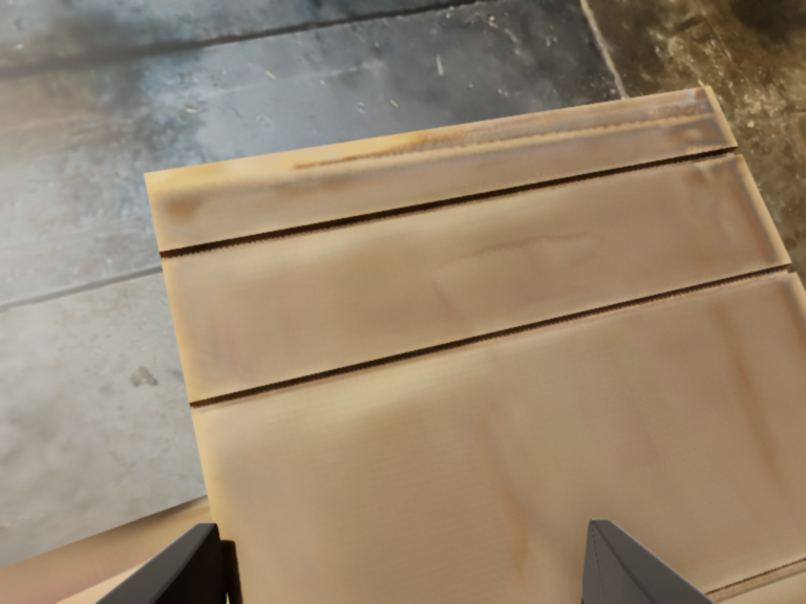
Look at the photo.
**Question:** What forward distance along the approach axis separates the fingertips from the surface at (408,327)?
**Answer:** Around 3.2 cm

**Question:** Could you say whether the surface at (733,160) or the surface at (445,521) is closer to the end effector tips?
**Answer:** The surface at (445,521)

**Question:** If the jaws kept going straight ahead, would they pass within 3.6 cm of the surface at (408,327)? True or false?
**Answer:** True

